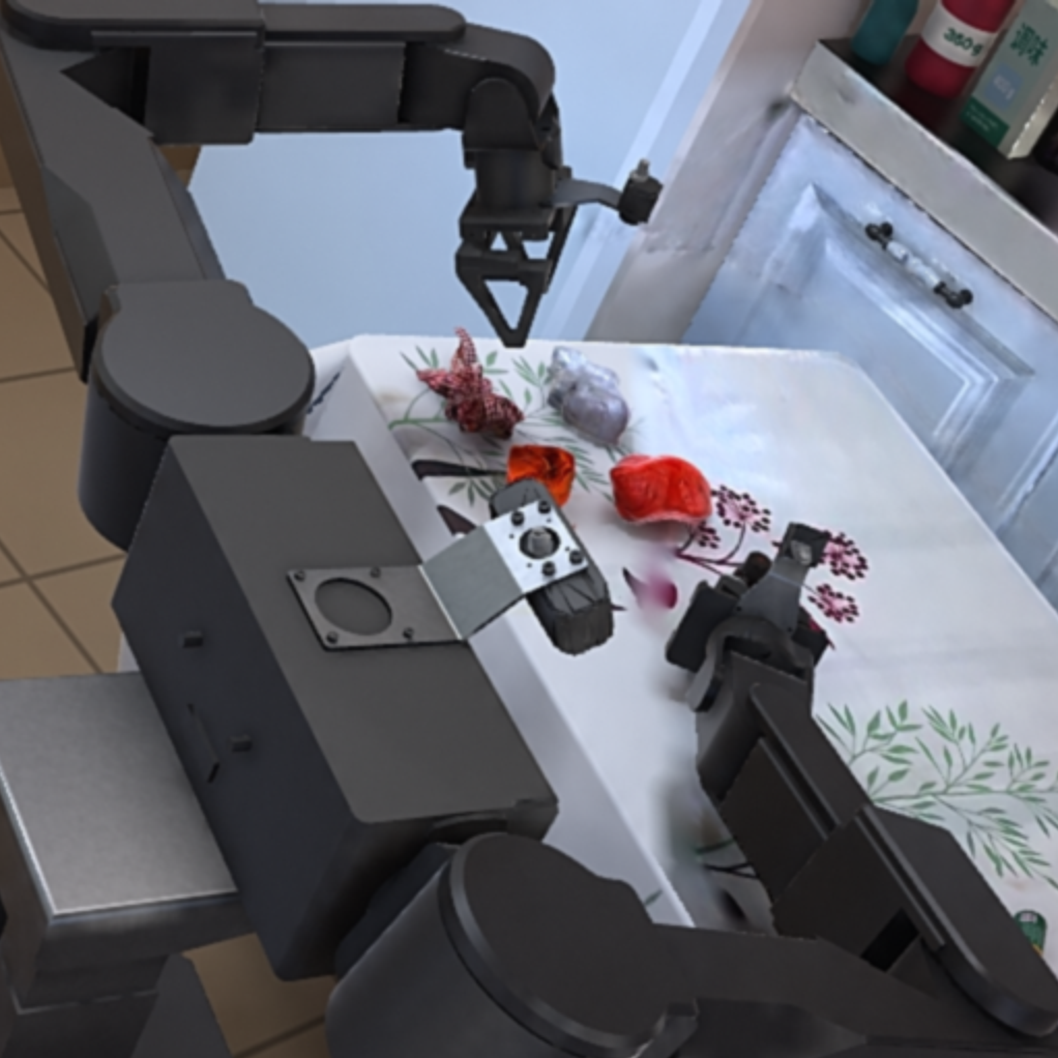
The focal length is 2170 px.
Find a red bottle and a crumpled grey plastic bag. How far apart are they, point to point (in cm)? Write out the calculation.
Red bottle: at (965, 36), depth: about 205.4 cm
Crumpled grey plastic bag: at (582, 381), depth: about 176.3 cm
Difference in the image plane: about 51.5 cm
Depth difference = 205.4 - 176.3 = 29.1 cm
Total distance = sqrt(difference in the image plane^2 + depth difference^2) = sqrt(51.5^2 + 29.1^2) = 59.2 cm
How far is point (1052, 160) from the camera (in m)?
2.055
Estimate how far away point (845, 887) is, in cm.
126.8
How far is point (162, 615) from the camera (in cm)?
111.5
